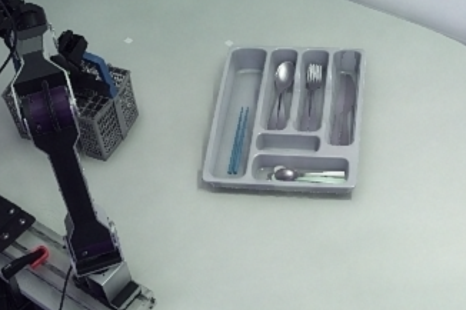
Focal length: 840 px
Find the true width of the grey drawer organizer located at (273, 150). Measure in m.

0.29 m.

Measure the grey drawer organizer located at (273, 150) to the utensil located at (292, 175), straight line. Measure in m.

0.09 m.

What's the camera depth reading for the utensil located at (292, 175), in m?

1.56 m.

